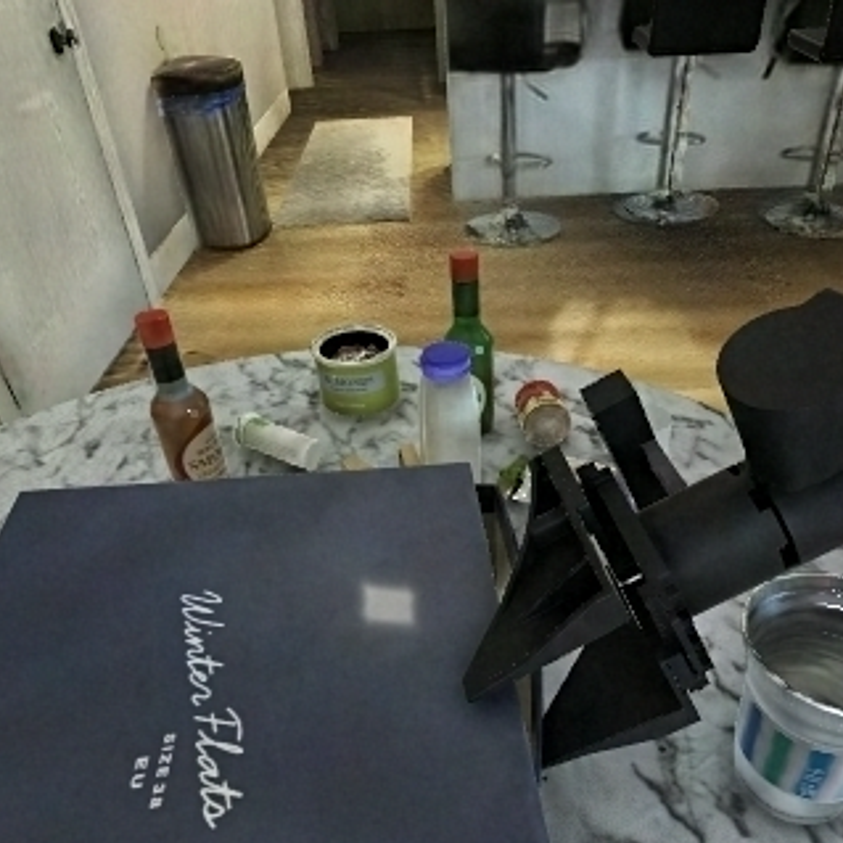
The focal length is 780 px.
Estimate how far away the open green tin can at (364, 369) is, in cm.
78.0
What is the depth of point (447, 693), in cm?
34.3
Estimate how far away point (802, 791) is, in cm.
41.5
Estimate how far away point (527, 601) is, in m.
0.350
